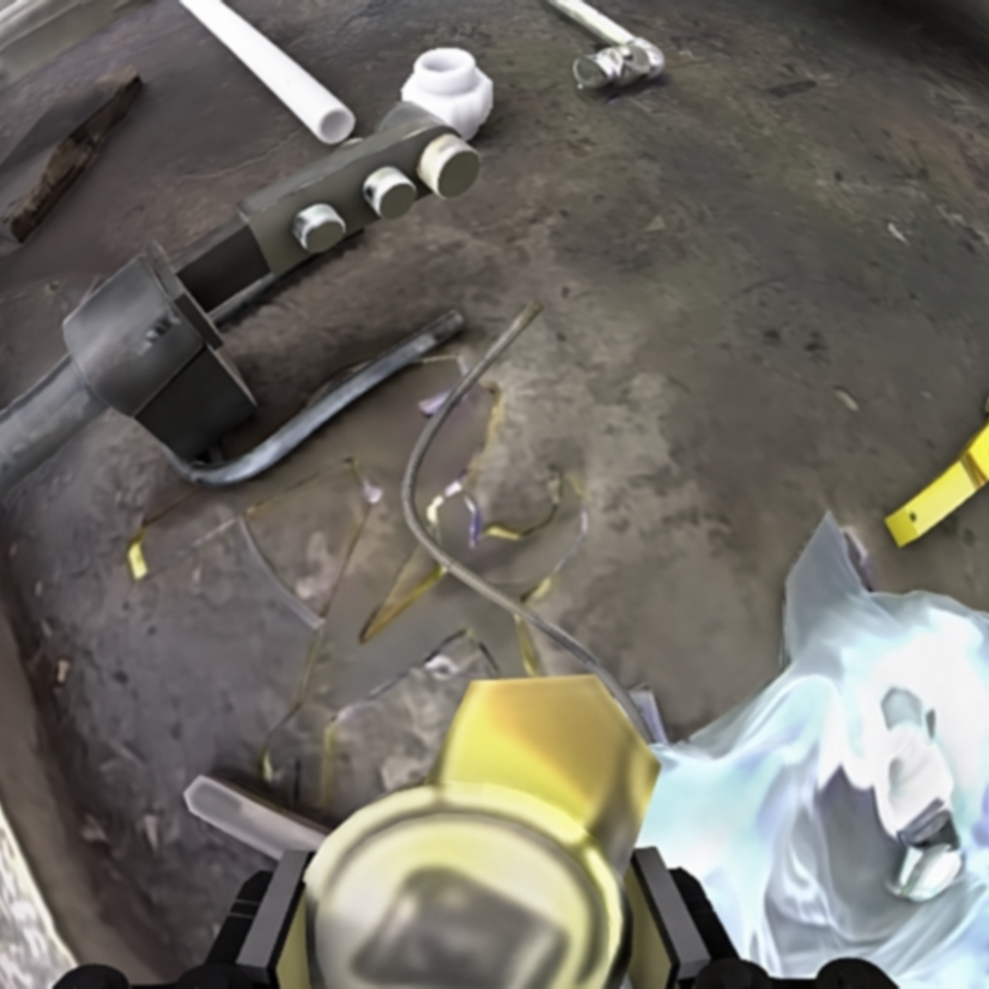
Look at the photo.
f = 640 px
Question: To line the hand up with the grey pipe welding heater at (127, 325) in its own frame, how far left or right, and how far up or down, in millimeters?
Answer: 142 millimeters left; 144 millimeters up

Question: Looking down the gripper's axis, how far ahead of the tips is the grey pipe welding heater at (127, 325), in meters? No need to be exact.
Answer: 0.13 meters

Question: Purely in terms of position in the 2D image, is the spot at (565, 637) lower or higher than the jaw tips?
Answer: Higher

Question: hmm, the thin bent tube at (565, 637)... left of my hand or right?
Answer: Right

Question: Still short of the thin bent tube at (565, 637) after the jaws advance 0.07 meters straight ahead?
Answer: Yes

